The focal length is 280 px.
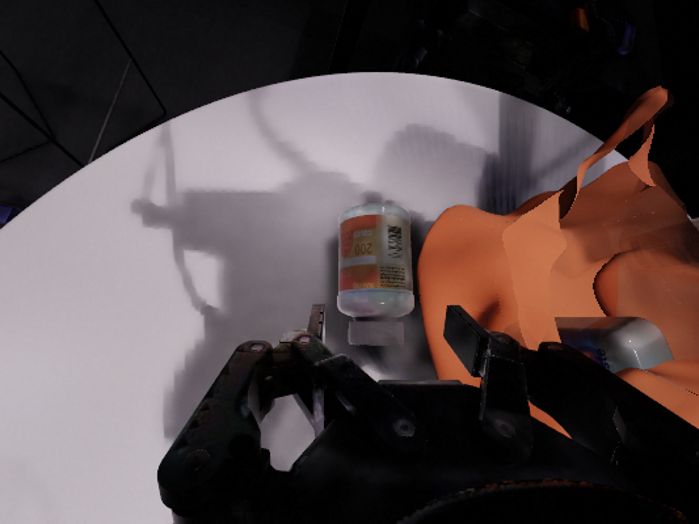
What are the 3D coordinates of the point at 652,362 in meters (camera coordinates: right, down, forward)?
(0.181, 0.060, 0.177)

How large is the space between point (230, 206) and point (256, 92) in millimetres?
111

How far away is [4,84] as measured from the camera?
1.078 m

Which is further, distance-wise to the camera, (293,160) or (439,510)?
(293,160)

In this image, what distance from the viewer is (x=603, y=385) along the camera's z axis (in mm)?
97

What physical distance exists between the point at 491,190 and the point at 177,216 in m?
0.295

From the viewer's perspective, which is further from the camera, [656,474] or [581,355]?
[581,355]

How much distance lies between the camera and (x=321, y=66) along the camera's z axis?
1.553m

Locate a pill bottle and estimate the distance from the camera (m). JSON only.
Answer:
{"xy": [369, 236], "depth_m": 0.193}

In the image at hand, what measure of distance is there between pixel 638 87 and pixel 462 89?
0.355 m

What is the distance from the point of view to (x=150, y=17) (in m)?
1.315

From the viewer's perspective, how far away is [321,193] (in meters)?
0.248

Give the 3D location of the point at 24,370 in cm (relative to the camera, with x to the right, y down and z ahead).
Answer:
(-20.1, 6.7, 16.8)

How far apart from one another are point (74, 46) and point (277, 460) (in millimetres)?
1851

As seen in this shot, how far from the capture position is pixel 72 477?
16.4cm

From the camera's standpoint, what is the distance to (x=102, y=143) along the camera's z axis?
1.142 m

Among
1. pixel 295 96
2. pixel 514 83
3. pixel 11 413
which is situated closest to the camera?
pixel 11 413

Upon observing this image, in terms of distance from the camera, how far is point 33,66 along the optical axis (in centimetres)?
112.3
